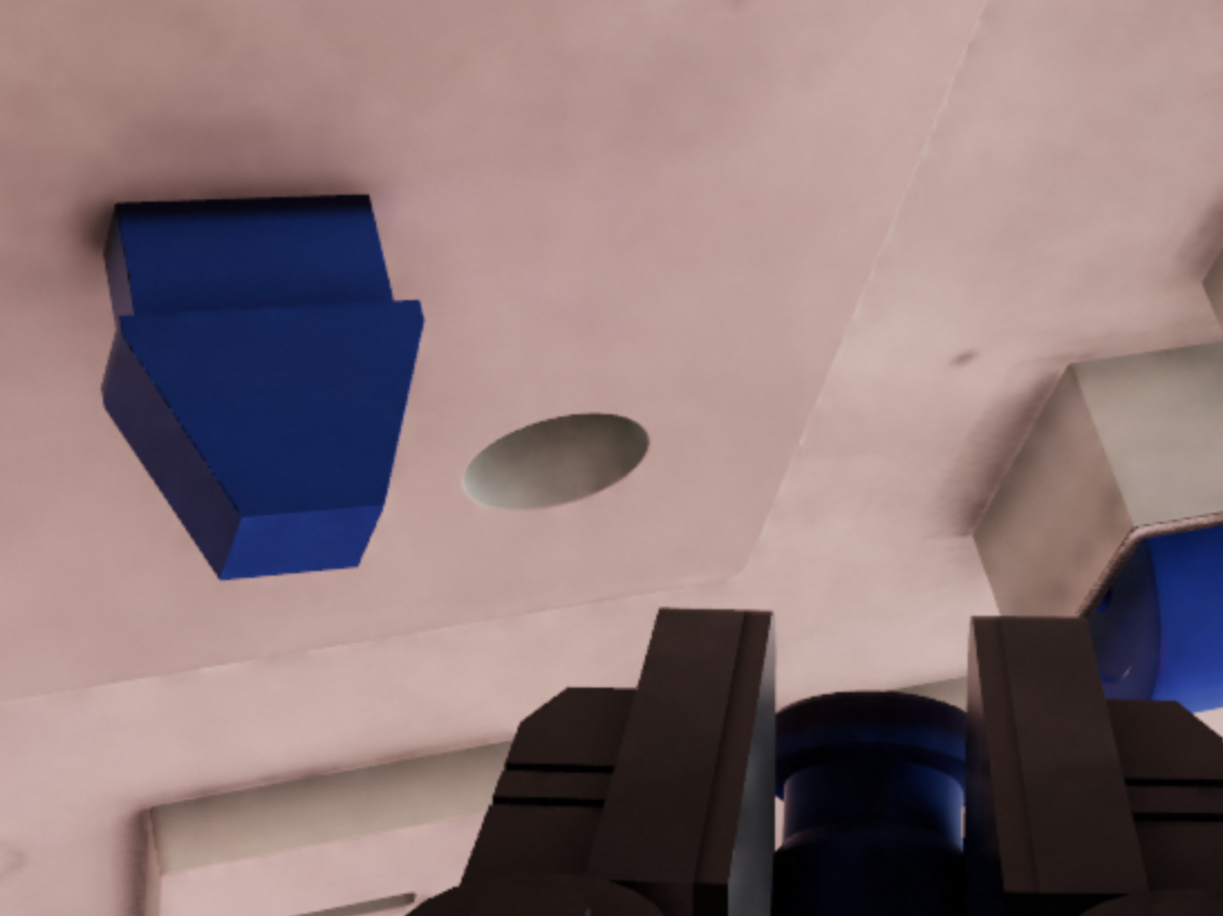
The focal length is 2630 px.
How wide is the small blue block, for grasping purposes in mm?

21 millimetres

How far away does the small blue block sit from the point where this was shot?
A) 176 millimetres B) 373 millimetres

A

